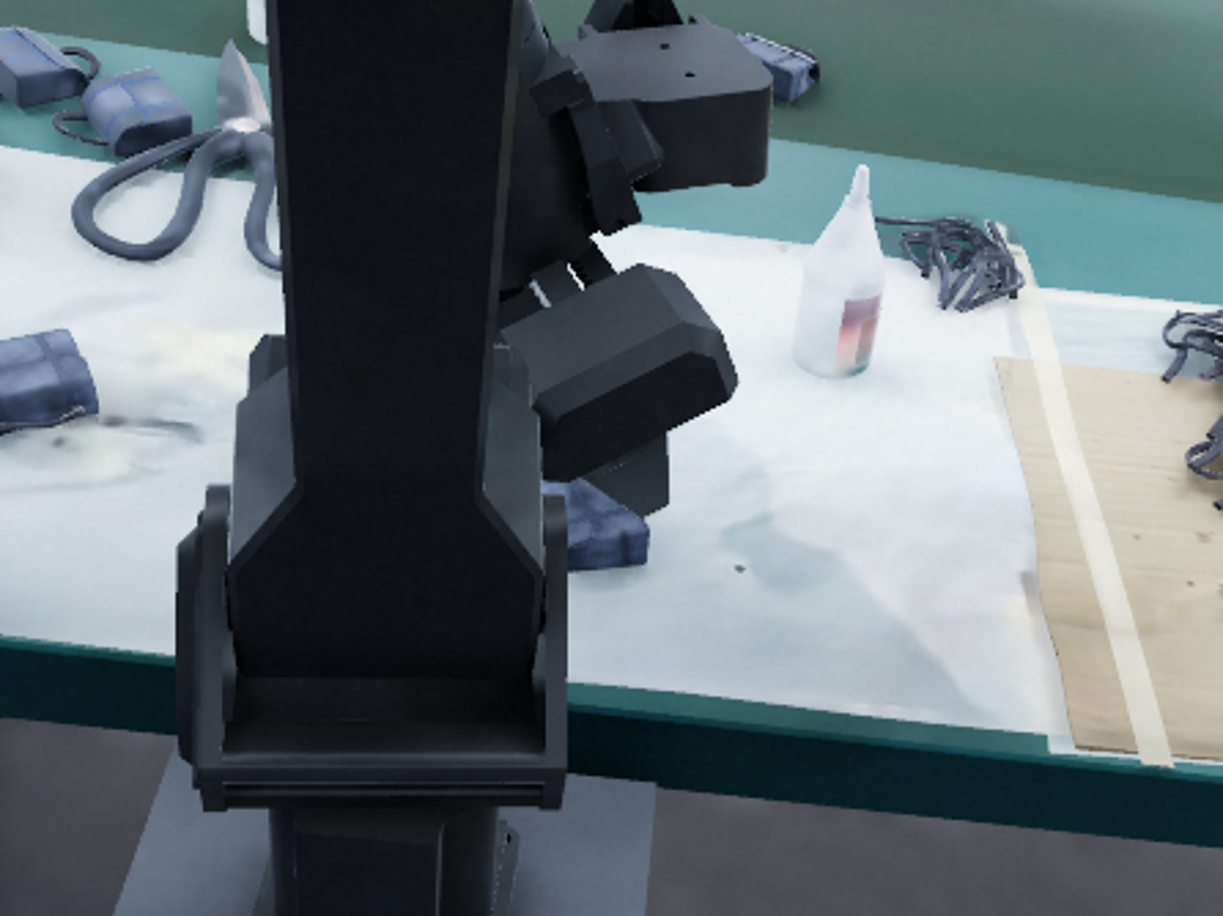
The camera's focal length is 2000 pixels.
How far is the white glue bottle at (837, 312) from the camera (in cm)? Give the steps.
True size ≈ 7.0 cm
Edges: (827, 378), (856, 203)
Size in the image = sqrt((856 - 827)^2 + (378 - 203)^2) = 177 px
Distance = focal length * true size / size in the image = 2000 * 7.0 / 177 = 79.1 cm
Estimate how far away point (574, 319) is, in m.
0.550
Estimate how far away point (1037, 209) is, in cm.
92.4
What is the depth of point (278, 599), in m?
0.444
